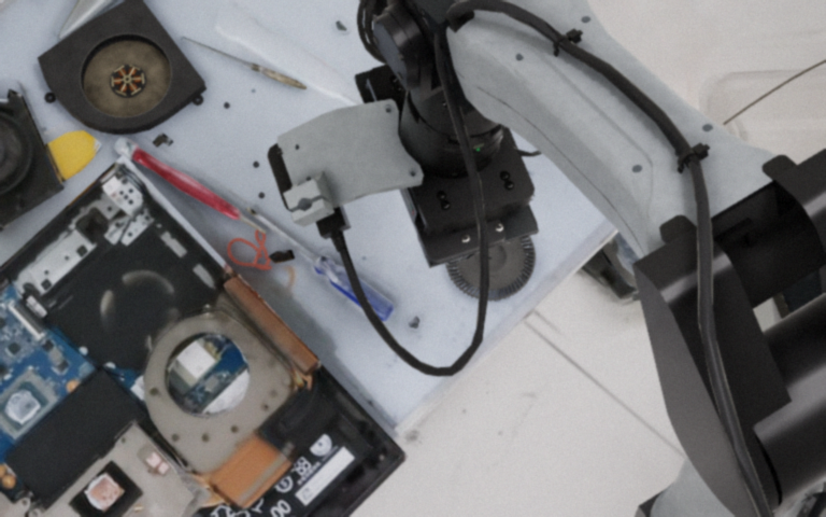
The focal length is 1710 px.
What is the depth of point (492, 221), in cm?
96.3
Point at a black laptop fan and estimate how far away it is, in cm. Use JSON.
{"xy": [140, 72], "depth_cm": 115.9}
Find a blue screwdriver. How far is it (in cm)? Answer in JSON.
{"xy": [339, 277], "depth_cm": 110.1}
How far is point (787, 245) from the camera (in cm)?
66.0
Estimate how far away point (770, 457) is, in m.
0.65
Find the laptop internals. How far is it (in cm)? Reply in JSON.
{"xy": [137, 490], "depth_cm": 103.1}
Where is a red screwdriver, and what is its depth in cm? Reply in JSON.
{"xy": [181, 179], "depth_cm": 112.5}
